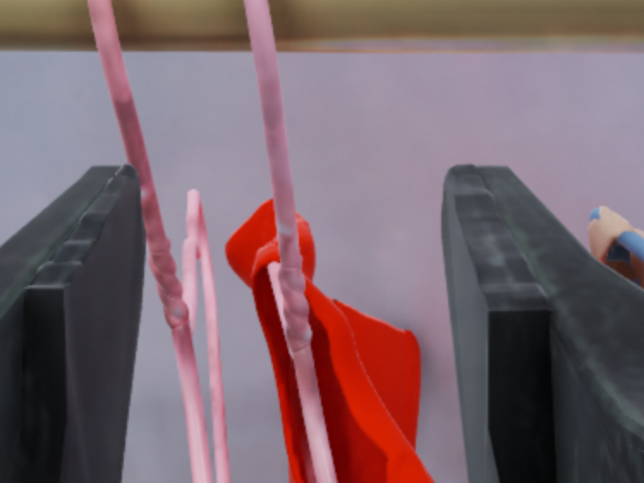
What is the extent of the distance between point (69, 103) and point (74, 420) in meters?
0.532

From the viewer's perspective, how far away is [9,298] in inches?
4.21

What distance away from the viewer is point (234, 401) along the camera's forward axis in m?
0.709

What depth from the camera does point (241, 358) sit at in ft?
2.275

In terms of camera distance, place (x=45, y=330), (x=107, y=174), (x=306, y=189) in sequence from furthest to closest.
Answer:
(x=306, y=189) → (x=107, y=174) → (x=45, y=330)

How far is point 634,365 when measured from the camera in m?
0.089

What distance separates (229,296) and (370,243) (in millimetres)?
82

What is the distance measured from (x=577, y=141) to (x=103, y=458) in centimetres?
49.6

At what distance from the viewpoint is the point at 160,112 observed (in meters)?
0.625

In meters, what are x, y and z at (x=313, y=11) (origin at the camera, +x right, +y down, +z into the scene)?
(-0.002, -0.044, 0.247)

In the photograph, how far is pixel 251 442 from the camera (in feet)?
2.367

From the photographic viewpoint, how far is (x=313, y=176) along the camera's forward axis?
632 mm

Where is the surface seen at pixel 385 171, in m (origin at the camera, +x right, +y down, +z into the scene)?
(0.031, -0.034, 0.625)

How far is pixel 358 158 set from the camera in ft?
2.045

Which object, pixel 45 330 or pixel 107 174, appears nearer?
pixel 45 330

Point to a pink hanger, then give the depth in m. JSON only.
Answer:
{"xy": [112, 66], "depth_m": 0.256}

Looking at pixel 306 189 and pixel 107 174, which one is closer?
pixel 107 174

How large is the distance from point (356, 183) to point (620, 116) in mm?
130
